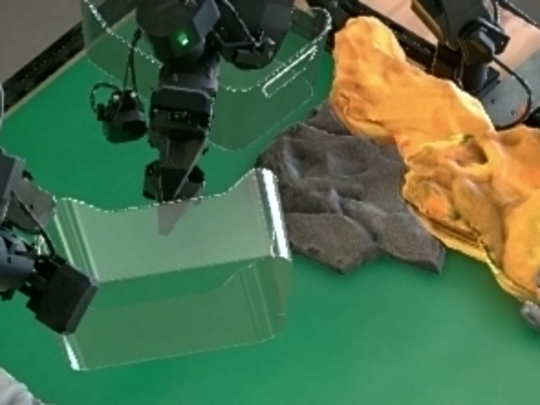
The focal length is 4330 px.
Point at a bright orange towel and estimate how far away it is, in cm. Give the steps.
Position in the image: (420, 107)
Opposite edges: (370, 137), (423, 71)
Span in the image = sqrt((423 - 370)**2 + (137 - 71)**2) = 85 px
Real span ~ 9.0 cm
Distance = focal length * real span / span in the image = 4330 * 9.0 / 85 = 458.5 cm
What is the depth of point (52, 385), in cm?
441.8
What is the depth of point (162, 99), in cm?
432.8
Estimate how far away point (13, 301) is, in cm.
449.4
